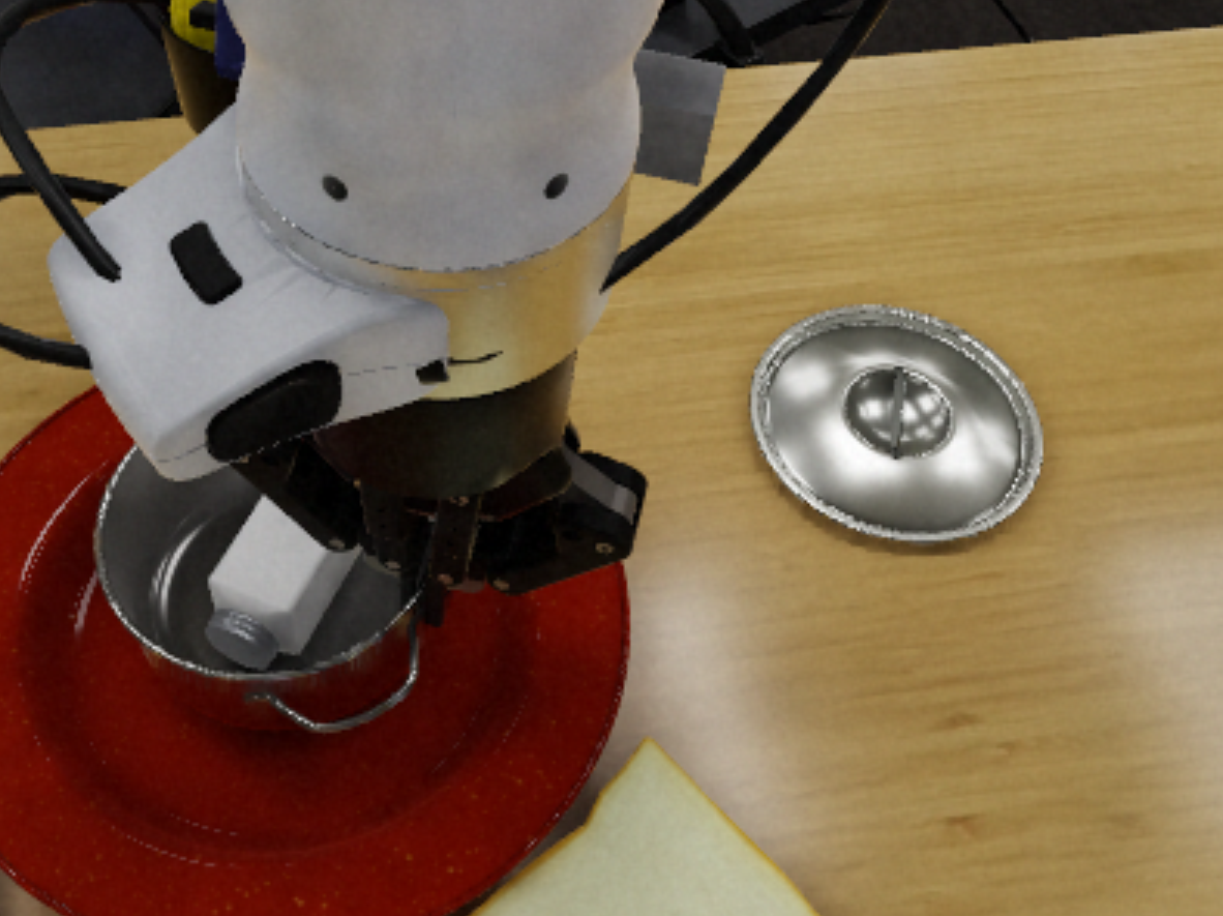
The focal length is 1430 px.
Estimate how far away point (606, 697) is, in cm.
50.1
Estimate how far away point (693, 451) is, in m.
0.60
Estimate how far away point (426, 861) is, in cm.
46.6
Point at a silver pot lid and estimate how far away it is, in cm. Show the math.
Pixel: (864, 399)
Opposite edges: (762, 357), (1030, 491)
Span in the image = √((1030 - 762)² + (491 - 357)²) = 300 px
True span ≈ 12.1 cm
Distance from the camera = focal length × true span / span in the image = 1430 × 12.1 / 300 = 57.7 cm
